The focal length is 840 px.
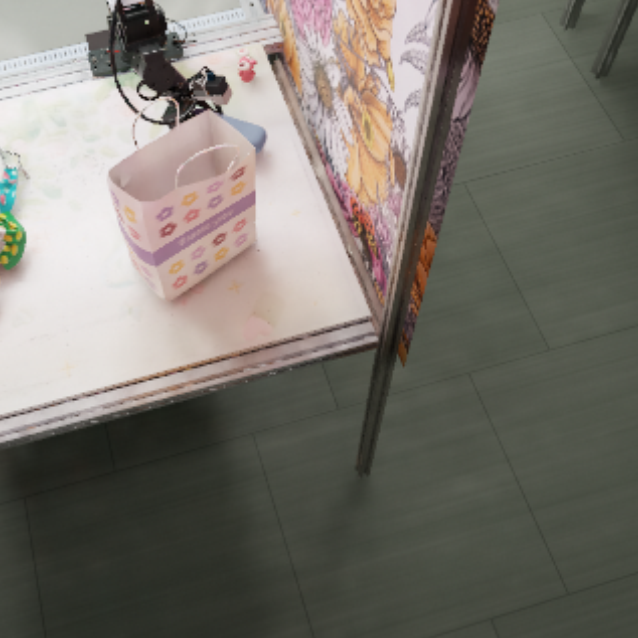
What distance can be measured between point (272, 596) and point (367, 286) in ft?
2.77

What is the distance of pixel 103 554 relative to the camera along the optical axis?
2.02 m

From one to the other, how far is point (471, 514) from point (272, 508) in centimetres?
49.0

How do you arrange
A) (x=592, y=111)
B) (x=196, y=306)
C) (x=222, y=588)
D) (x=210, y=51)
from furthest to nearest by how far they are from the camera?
1. (x=592, y=111)
2. (x=222, y=588)
3. (x=210, y=51)
4. (x=196, y=306)

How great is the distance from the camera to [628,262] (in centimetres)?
246.9

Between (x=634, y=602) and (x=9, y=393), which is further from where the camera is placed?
(x=634, y=602)

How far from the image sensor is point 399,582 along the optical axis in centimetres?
200.8

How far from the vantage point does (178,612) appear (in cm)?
195.6

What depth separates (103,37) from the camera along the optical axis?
71.33 inches

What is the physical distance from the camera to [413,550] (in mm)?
2046

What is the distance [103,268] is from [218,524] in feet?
2.69

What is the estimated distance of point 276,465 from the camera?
2140 millimetres

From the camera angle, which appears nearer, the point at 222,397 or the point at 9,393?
the point at 9,393

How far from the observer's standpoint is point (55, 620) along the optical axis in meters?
1.94

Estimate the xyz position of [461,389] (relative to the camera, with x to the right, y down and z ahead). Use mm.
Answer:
(376, 187, 2259)

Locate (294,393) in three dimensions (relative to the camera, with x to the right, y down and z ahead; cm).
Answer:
(-6.6, 19.9, 224.1)

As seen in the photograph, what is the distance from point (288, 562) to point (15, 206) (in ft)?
3.44
